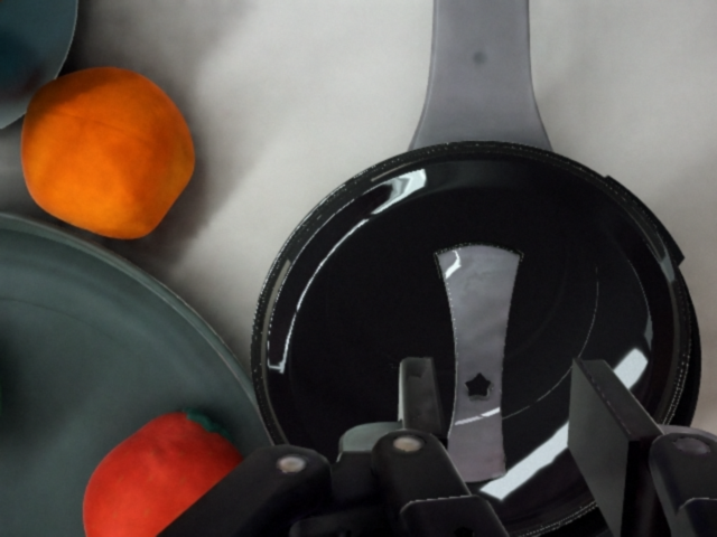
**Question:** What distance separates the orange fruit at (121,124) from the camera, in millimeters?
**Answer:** 232 mm.

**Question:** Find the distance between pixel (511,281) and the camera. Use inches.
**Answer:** That's 7.1 in.

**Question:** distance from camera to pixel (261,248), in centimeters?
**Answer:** That's 28.1 cm.

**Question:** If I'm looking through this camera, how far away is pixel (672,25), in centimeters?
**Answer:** It's about 25.6 cm away.

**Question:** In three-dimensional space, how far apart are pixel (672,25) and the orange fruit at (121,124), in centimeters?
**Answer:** It's about 18.3 cm.

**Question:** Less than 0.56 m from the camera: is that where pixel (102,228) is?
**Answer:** yes

